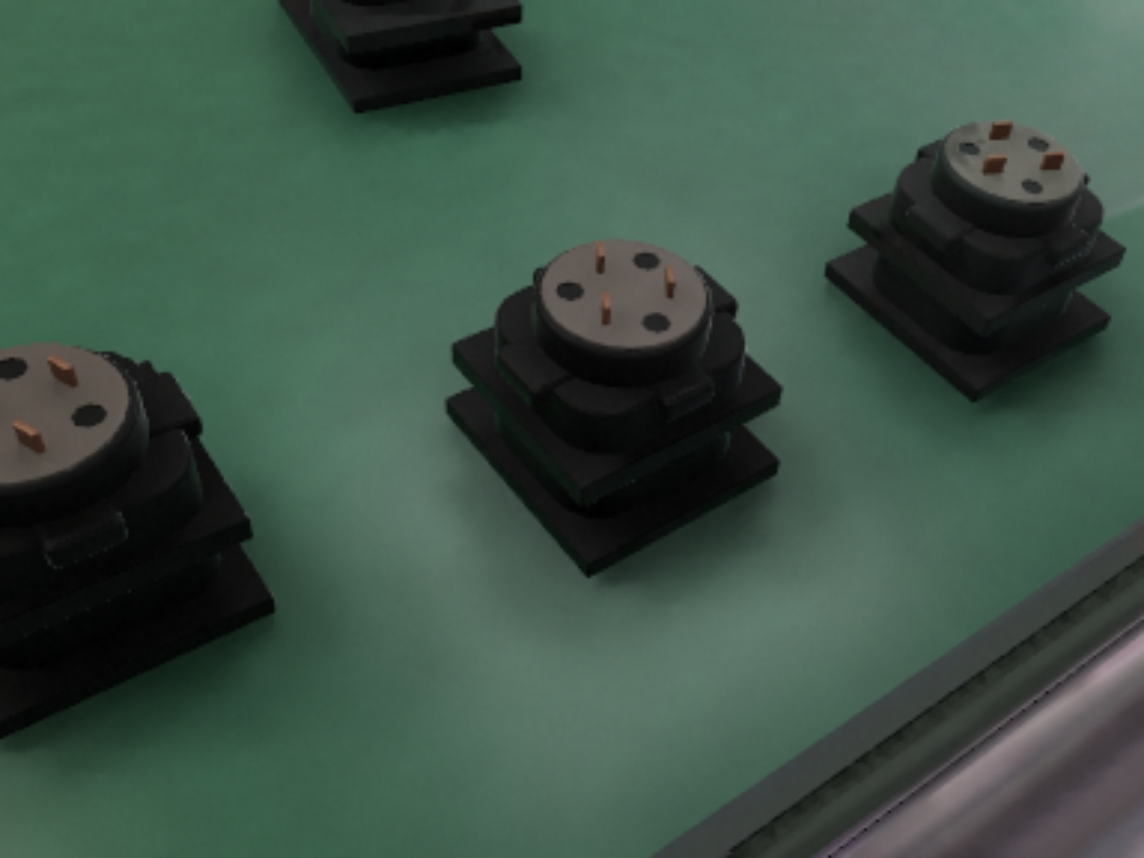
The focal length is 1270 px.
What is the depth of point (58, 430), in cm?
16.7
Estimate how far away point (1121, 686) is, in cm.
17.3
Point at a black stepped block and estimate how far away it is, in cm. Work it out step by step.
Position in the image: (969, 251)
Edge pixels: (899, 341), (1084, 172)
Size in the image = √((1084 - 899)² + (341 - 172)²) = 251 px
Real size ≈ 4.7 cm
Depth = focal length · real size / size in the image = 1270 · 4.7 / 251 = 23.8 cm
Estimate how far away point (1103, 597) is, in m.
0.166
